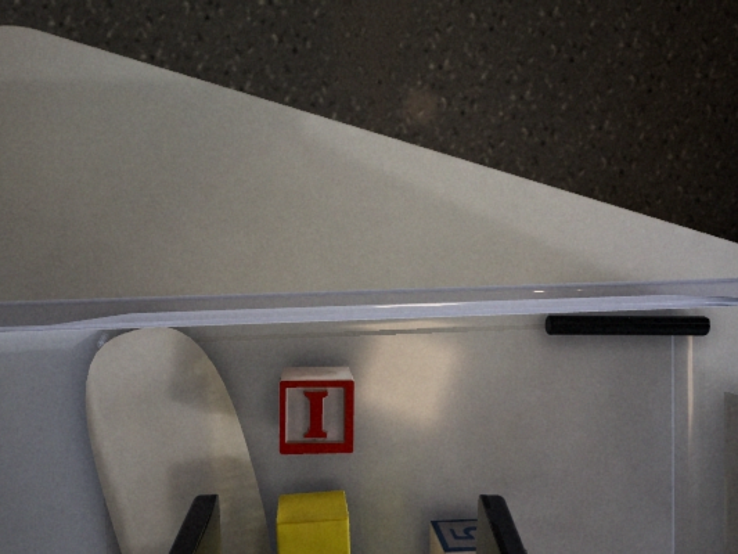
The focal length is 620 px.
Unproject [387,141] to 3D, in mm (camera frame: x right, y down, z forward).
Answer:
(8, -61, 280)

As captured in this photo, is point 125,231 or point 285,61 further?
point 285,61

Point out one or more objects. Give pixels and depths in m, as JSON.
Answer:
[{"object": "black marker", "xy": [699, 324], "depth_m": 0.287}]

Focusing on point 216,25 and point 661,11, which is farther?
point 661,11

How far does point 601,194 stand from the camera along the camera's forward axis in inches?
41.39

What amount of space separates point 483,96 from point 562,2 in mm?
203

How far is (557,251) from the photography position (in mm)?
291

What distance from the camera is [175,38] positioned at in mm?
969

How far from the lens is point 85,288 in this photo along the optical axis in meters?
0.270

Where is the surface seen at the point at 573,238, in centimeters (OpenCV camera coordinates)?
(9.5, -1.8, 29.1)

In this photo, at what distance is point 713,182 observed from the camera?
1.070 metres

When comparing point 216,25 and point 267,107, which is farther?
point 216,25

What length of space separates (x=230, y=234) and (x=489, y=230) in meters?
0.117

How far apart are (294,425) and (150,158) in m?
0.131

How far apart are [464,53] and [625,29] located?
0.903ft

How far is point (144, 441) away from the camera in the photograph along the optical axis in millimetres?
267

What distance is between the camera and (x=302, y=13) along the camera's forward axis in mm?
987

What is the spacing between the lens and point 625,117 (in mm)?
1049
